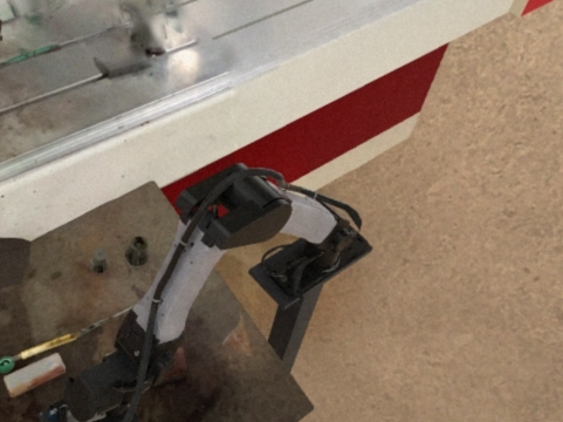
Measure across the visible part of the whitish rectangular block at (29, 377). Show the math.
True size ≈ 9.6 cm
Edges: (7, 388), (62, 361)
Apparent size = √((62 - 7)² + (388 - 361)²) = 61 px
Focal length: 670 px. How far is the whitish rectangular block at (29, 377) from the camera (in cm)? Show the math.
Depth = focal length · true size / apparent size = 670 · 9.6 / 61 = 105.4 cm
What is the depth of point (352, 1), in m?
1.502
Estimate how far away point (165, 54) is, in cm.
130.2
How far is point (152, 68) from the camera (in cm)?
126.9
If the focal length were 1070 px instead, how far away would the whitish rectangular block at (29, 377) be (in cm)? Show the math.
Depth = focal length · true size / apparent size = 1070 · 9.6 / 61 = 168.4 cm
